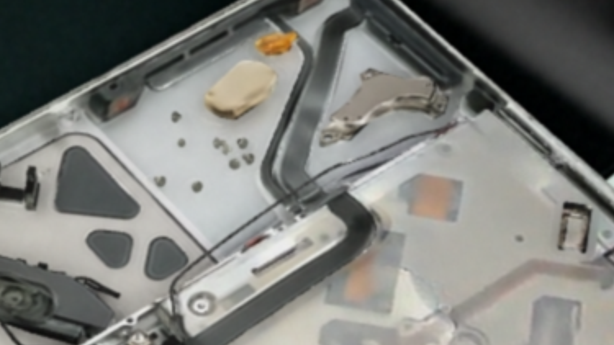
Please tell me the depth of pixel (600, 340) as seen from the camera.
Roughly 664 millimeters.
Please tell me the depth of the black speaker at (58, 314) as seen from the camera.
Roughly 672 millimeters.
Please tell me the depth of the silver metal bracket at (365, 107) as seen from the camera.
Roughly 732 millimeters.
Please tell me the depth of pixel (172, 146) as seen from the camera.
Roughly 725 millimeters.
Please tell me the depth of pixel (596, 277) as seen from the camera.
Roughly 680 millimeters.
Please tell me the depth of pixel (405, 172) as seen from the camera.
Roughly 704 millimeters.
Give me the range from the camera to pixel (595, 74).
Roughly 752 millimeters.
